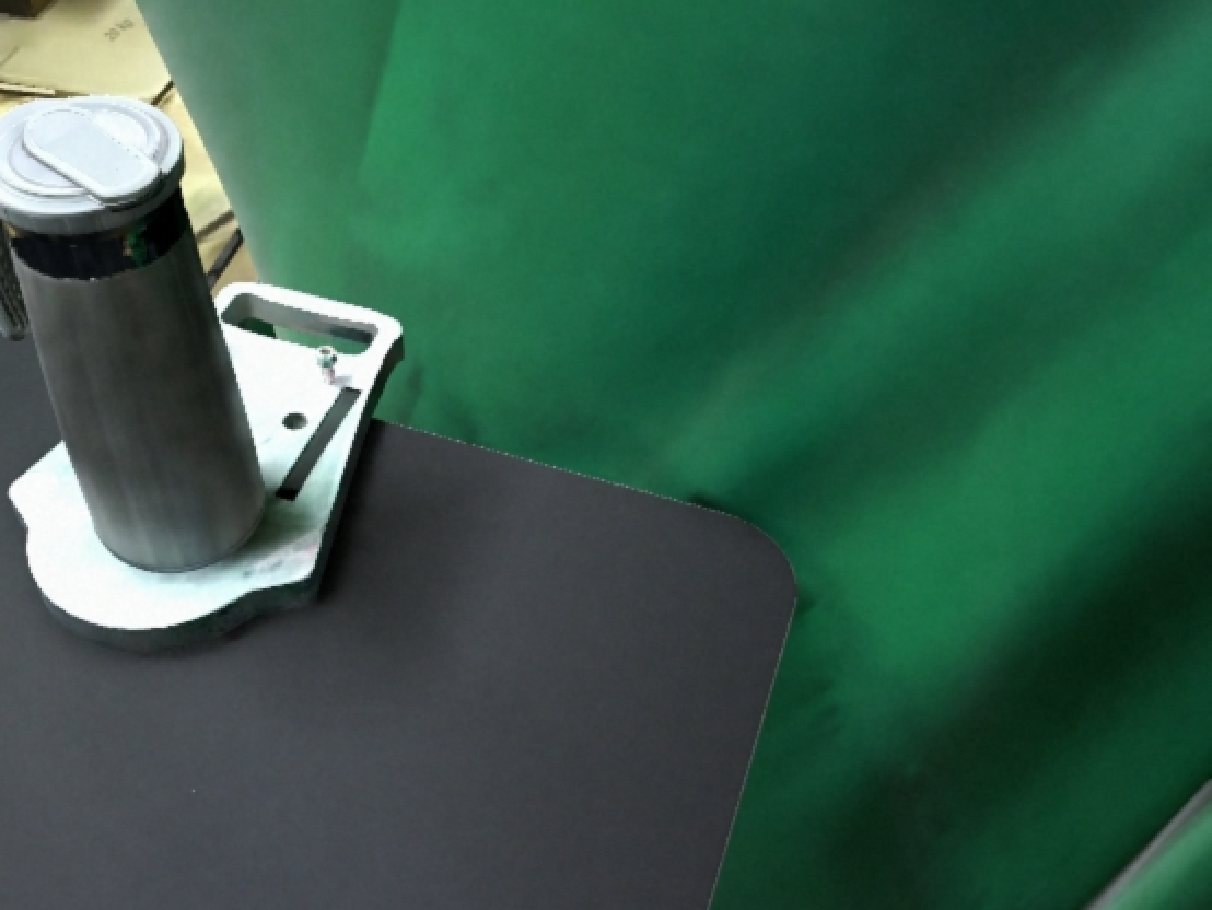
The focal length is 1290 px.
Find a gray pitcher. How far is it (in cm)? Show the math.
Location: (130, 331)
Edges: (43, 379), (220, 327)
Span in the image = √((220 − 43)² + (379 − 327)²) = 184 px
Physical span ≈ 8.6 cm
Depth = focal length × physical span / span in the image = 1290 × 8.6 / 184 = 60.3 cm
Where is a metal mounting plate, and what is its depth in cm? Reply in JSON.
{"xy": [287, 429], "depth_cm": 77.3}
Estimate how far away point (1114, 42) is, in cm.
43.2
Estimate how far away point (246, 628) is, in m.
0.704
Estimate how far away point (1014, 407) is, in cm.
53.8
